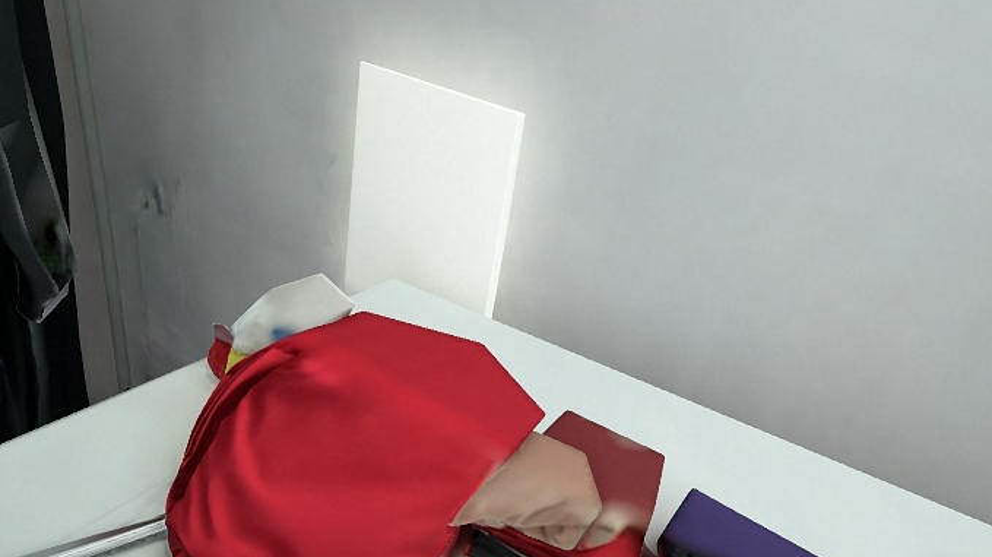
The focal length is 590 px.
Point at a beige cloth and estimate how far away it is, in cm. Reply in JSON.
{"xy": [514, 502], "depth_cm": 43.6}
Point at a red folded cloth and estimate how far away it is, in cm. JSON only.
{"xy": [384, 405], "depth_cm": 45.3}
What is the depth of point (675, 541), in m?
0.470
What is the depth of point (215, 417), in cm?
44.3
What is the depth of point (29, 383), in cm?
93.3
